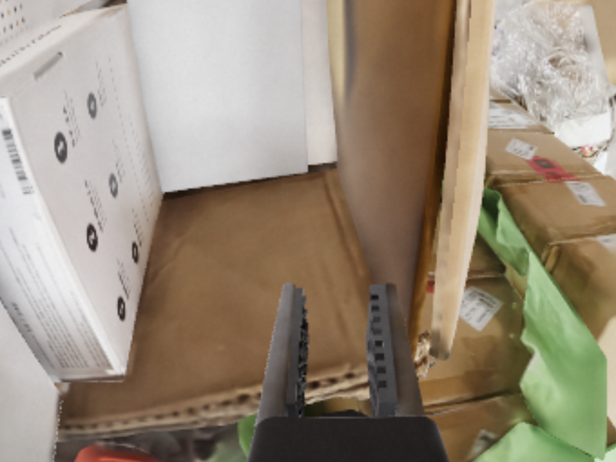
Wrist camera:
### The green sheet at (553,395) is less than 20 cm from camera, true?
No.

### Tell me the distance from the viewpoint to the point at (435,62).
12.7 cm.

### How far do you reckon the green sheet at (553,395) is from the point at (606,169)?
125.0 cm.

